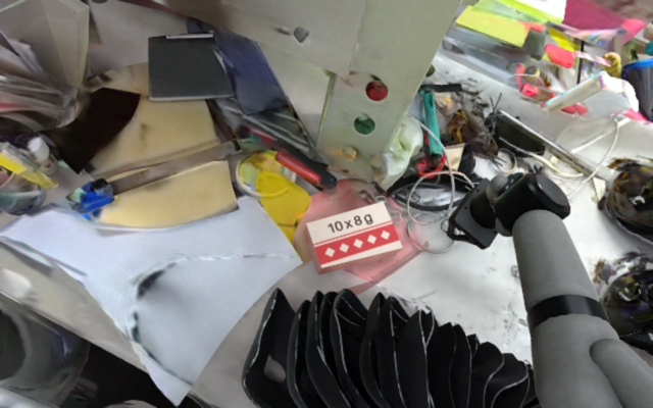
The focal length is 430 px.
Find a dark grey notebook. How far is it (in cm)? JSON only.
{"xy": [185, 56], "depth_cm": 75.8}
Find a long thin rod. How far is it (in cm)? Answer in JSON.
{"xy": [557, 147], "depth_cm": 87.4}
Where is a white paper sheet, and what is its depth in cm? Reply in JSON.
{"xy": [162, 301], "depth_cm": 62.7}
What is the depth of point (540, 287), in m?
0.389
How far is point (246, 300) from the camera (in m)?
0.649
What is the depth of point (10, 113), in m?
0.674
